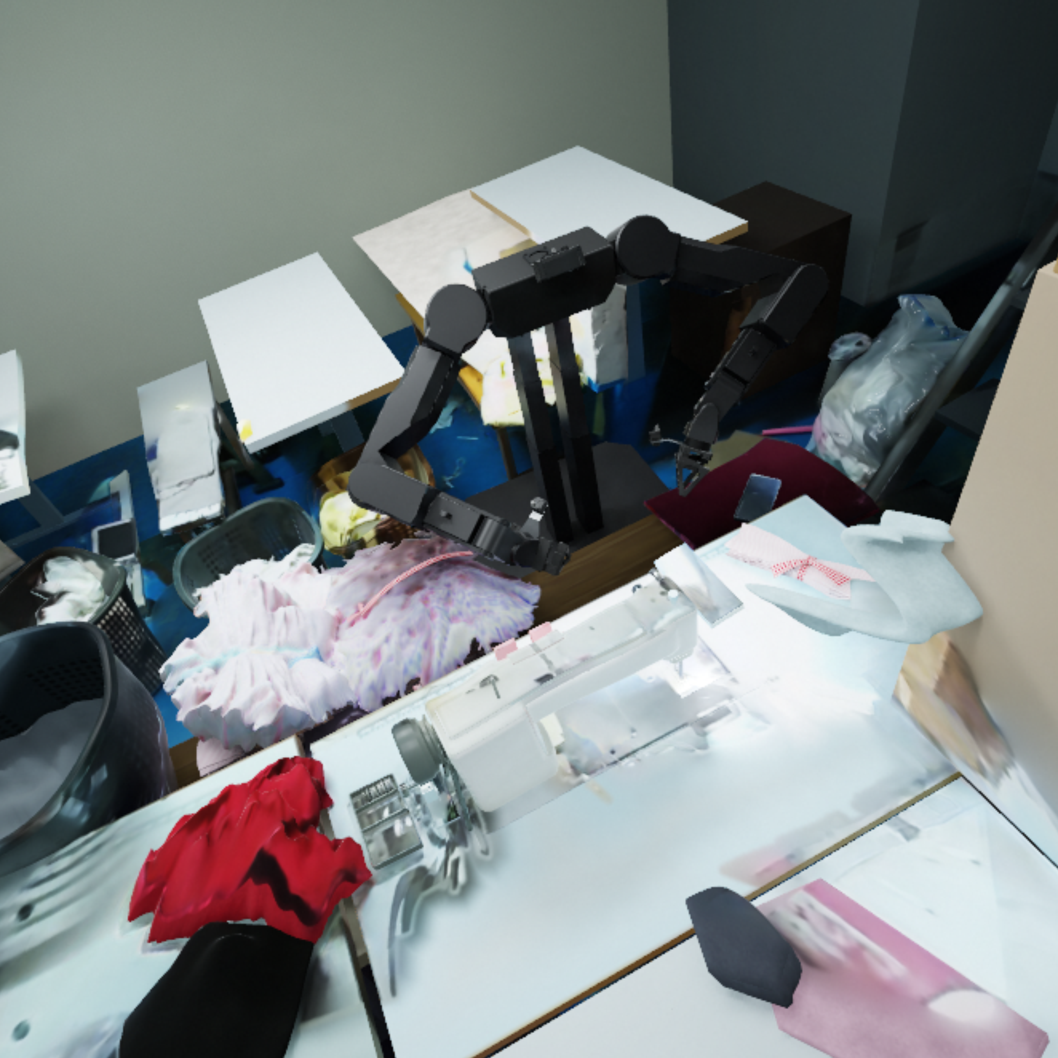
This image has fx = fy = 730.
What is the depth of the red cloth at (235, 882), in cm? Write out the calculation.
Real span ≈ 28.6 cm
Edges: (150, 927), (327, 835)
Apparent span = √((327 − 150)² + (927 − 835)²) = 199 px
Depth = focal length × real span ÷ apparent span = 730 × 28.6 ÷ 199 = 104.9 cm
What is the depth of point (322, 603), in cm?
163.0
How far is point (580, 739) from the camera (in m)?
1.162
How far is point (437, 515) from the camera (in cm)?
138.5
